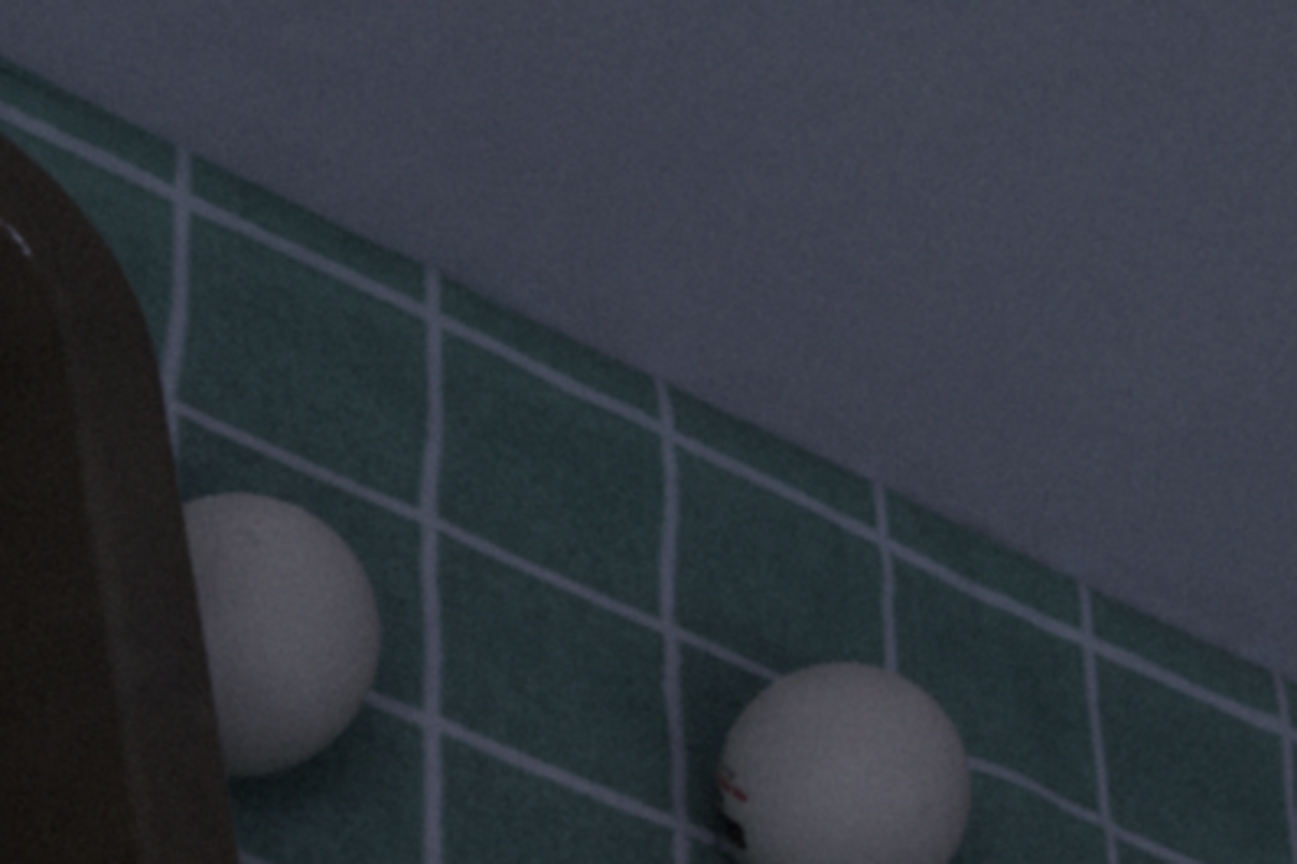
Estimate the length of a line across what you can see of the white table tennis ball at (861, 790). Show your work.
Real span ≈ 3.9 cm
Opposite edges: (717, 790), (971, 790)
Apparent span = 971 - 717 = 254 px
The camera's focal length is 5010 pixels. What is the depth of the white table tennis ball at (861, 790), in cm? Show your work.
Depth = focal length · real span / apparent span = 5010 · 3.9 / 254 = 76.9 cm
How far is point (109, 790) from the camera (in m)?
0.581
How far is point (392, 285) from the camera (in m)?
0.804
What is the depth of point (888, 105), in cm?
80.0
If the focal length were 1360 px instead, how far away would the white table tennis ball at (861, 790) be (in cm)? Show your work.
Depth = focal length · real span / apparent span = 1360 · 3.9 / 254 = 20.9 cm
